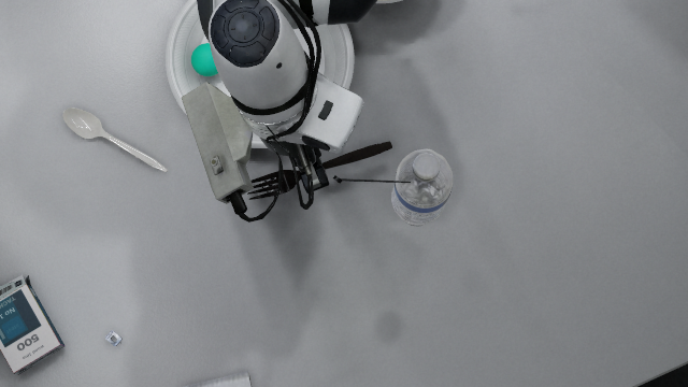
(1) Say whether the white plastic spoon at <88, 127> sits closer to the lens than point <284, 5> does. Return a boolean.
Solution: False
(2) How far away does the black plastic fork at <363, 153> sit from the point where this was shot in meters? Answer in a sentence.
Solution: That's 1.80 m.
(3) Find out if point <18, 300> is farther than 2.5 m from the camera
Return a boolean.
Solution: False
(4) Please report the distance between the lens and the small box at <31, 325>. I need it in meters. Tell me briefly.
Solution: Looks like 1.77 m.
